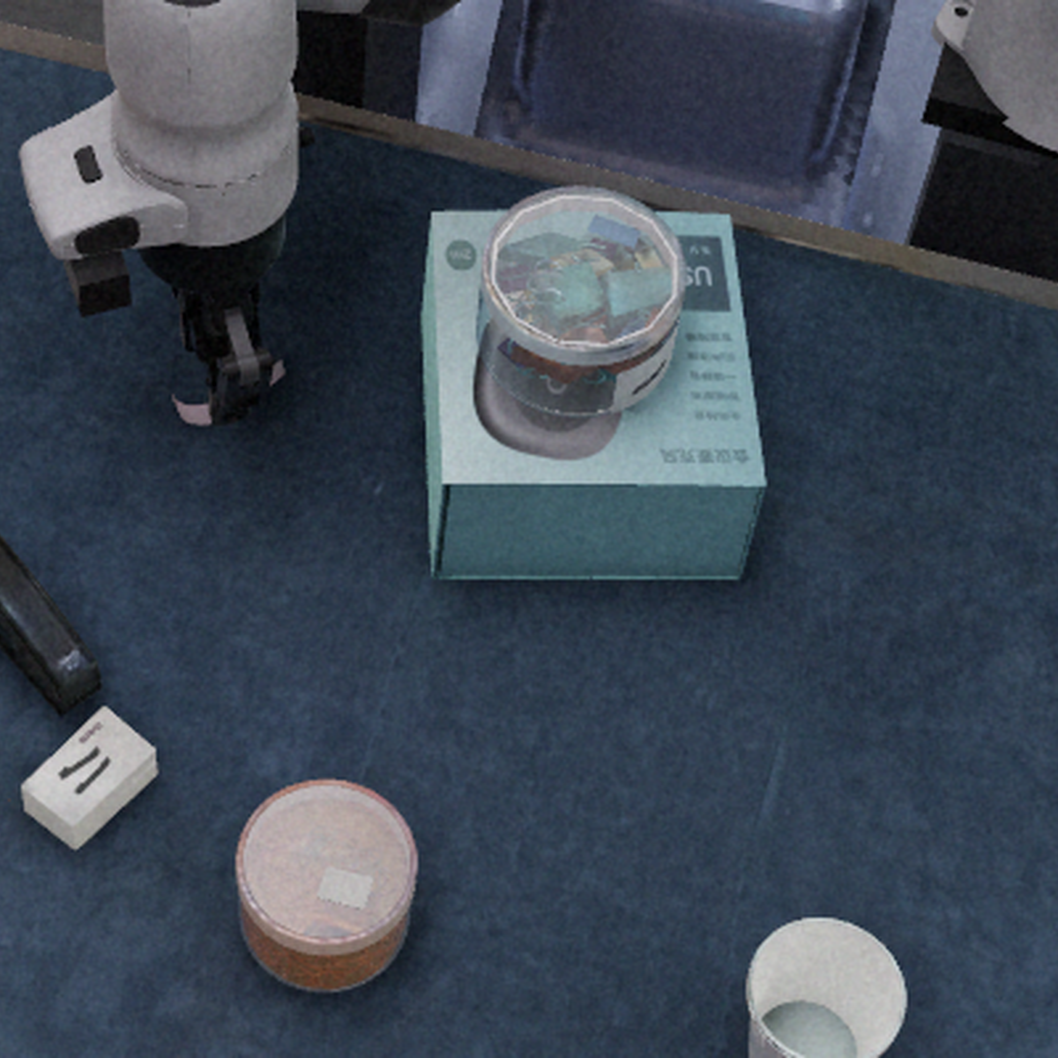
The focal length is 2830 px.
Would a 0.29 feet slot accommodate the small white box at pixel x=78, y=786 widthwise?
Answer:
yes
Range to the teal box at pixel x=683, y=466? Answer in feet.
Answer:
4.7
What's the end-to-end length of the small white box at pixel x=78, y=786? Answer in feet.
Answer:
0.2
